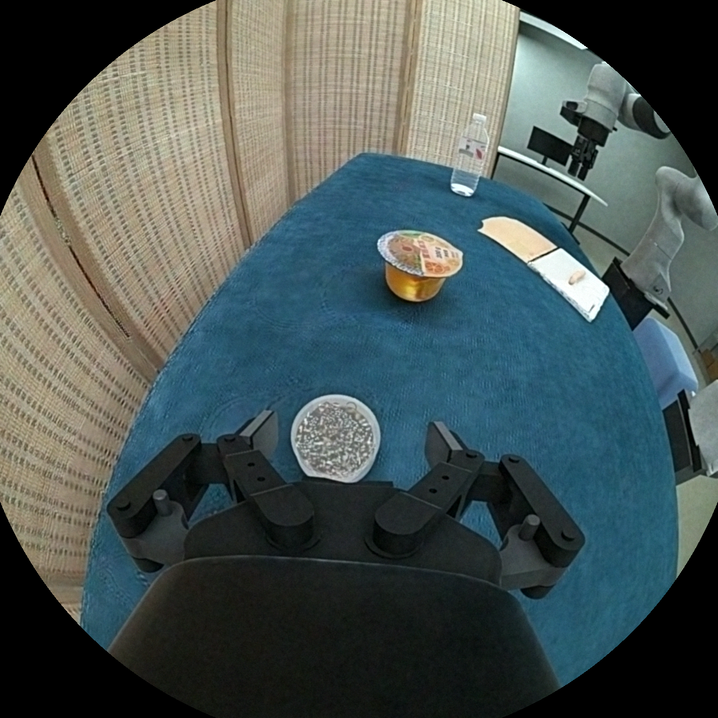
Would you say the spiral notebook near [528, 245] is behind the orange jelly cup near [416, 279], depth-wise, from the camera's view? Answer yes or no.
Yes.
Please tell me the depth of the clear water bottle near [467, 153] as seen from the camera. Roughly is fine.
Approx. 18in.
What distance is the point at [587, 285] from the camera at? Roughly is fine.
Approx. 15in.
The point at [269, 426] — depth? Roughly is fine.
Approx. 5in.
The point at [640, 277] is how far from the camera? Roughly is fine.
Approx. 16in.
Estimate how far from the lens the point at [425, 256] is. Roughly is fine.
Approx. 10in.
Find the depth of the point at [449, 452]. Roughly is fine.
Approx. 4in.
